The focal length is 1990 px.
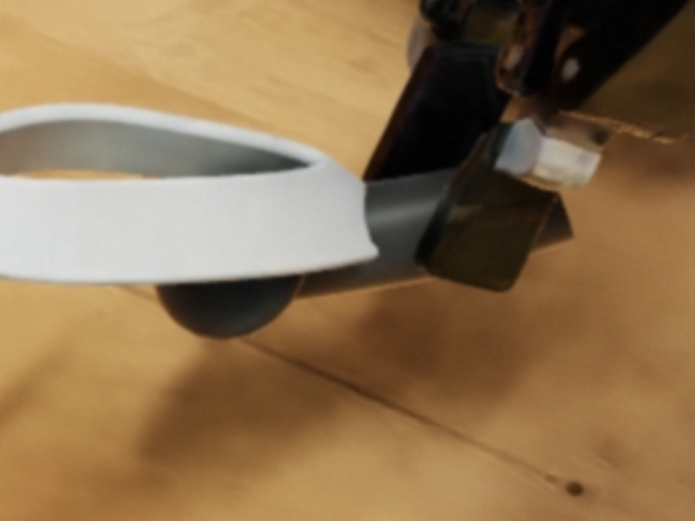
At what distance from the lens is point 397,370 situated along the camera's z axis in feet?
1.59

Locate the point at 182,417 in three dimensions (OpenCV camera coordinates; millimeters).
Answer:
(-39, 37, 470)

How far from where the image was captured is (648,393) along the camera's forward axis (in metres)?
0.49

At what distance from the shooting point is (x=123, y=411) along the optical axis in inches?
18.49

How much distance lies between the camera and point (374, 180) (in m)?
0.42

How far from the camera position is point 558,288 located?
1.675ft

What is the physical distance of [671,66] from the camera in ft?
1.16

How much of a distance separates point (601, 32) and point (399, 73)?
0.21 metres

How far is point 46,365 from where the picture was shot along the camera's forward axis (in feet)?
1.57

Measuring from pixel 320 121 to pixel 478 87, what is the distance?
0.458 feet

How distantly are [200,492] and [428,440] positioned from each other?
5.6cm

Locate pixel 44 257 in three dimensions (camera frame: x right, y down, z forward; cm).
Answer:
(-5.3, -0.1, 34.8)

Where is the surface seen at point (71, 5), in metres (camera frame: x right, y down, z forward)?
(-0.080, -0.074, 0.580)

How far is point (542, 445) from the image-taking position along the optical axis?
47.2cm

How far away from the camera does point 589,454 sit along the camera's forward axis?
471mm
